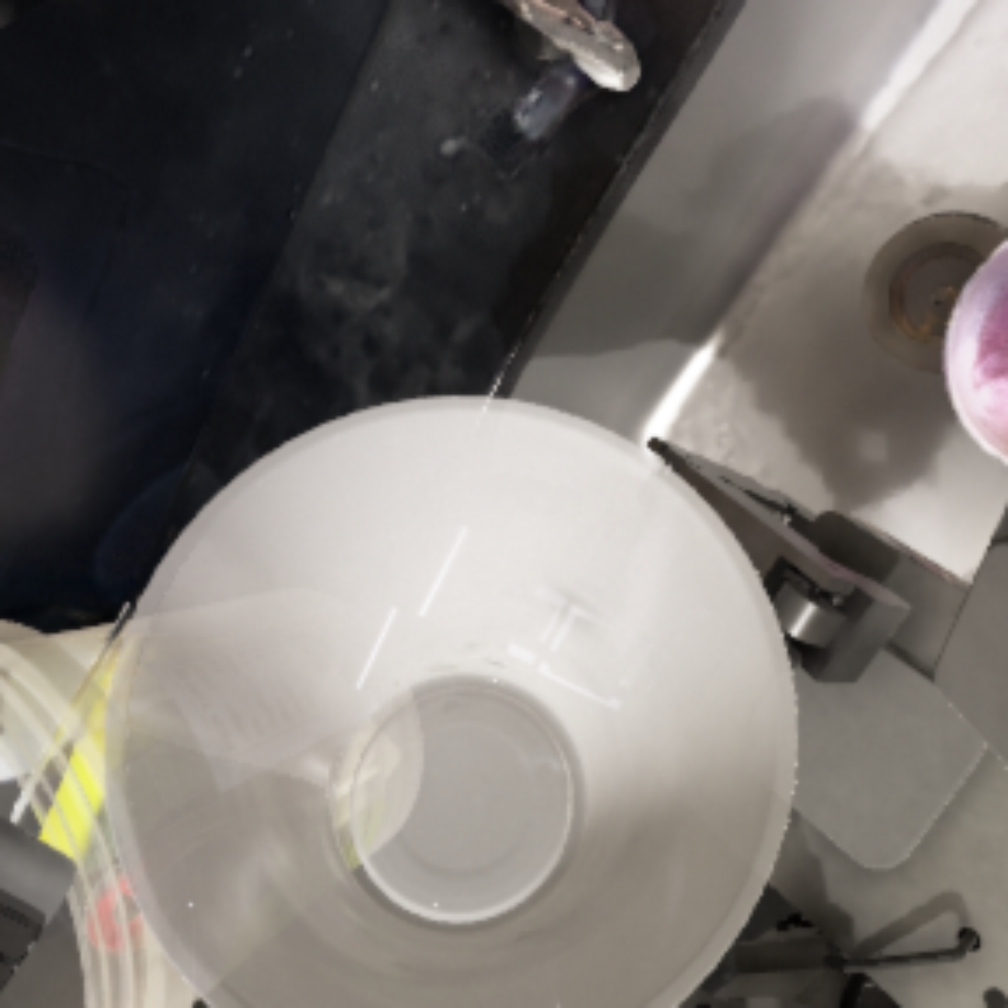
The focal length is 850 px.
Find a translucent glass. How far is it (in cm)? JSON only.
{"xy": [488, 628], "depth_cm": 17.6}
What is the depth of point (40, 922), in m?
0.092
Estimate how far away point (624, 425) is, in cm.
52.7
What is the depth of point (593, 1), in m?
0.335
